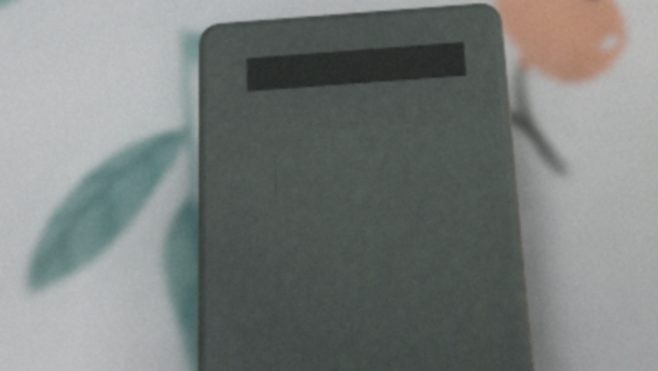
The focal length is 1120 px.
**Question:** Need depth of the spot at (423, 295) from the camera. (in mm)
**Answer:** 153 mm.

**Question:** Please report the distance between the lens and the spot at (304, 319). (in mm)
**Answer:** 154 mm.

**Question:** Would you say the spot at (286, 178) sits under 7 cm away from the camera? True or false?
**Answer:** False.

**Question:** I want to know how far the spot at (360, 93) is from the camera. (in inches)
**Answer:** 6.5 in.

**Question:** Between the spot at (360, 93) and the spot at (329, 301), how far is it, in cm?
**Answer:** 3.1 cm.

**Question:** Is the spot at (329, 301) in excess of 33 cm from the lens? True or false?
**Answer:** False.

